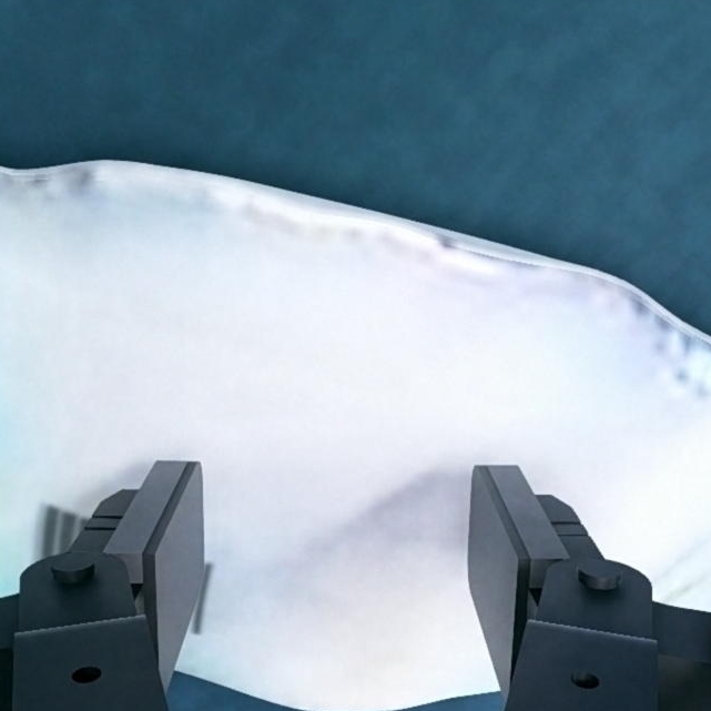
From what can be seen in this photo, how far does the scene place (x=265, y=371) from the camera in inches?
6.03

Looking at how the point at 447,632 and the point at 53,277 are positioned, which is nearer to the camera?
the point at 53,277

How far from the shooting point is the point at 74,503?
0.16 m

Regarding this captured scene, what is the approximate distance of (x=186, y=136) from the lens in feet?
0.54

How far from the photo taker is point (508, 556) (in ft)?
0.41

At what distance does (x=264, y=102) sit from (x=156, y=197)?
30 mm

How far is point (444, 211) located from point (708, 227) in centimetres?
4.9

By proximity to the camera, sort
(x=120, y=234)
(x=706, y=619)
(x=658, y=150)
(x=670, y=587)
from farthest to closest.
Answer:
(x=670, y=587) > (x=658, y=150) > (x=120, y=234) > (x=706, y=619)

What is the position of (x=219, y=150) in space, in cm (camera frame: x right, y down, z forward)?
(-2.4, -3.6, 16.6)

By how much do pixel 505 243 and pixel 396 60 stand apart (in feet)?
0.12

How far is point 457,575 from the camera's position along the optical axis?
17.1cm

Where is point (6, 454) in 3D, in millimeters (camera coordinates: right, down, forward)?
(-59, 17, 162)

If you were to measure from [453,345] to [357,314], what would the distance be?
1.6 centimetres

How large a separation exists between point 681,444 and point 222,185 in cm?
9.0

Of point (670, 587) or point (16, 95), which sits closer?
point (16, 95)

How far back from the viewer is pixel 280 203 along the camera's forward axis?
145 mm

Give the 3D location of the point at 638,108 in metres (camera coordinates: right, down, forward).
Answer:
(0.049, -0.043, 0.166)

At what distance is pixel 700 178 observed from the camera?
17.1 centimetres

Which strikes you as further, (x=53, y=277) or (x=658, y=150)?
(x=658, y=150)

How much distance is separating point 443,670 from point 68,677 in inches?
4.51

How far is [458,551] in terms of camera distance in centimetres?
16.8

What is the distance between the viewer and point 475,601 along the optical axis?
0.15 metres

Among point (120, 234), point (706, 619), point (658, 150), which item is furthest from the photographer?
point (658, 150)
